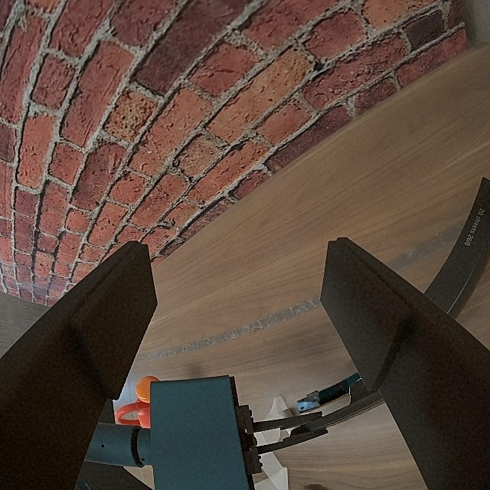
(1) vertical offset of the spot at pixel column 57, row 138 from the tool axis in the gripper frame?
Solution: Up by 0.095m
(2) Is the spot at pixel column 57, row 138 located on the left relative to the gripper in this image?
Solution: Yep
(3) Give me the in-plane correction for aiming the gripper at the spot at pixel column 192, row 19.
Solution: Left by 0.051m, then up by 0.219m
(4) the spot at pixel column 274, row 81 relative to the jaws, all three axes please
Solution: Right by 0.059m, then up by 0.152m, then forward by 0.300m
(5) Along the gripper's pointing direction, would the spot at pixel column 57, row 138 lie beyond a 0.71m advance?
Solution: Nope
